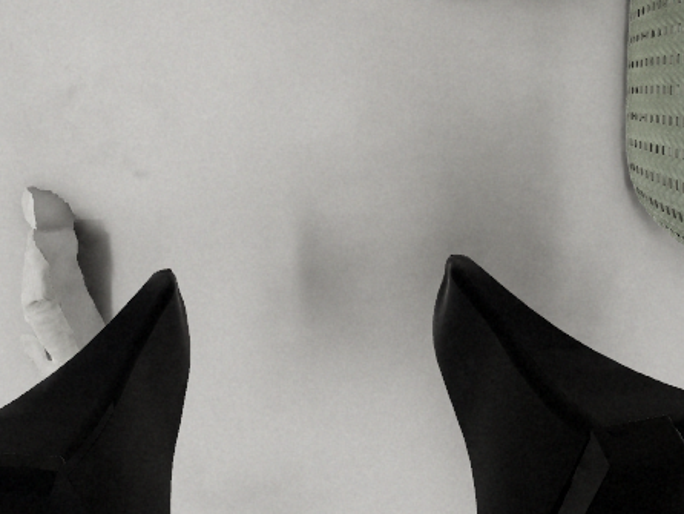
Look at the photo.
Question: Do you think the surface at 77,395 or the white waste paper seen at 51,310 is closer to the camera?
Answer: The surface at 77,395.

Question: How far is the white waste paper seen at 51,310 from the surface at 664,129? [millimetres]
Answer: 231 mm.

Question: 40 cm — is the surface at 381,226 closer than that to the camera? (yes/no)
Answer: Yes.

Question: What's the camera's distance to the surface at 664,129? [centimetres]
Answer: 17.5 cm.

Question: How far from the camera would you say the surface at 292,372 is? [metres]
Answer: 0.241 m.

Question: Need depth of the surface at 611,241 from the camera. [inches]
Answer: 9.3 in.

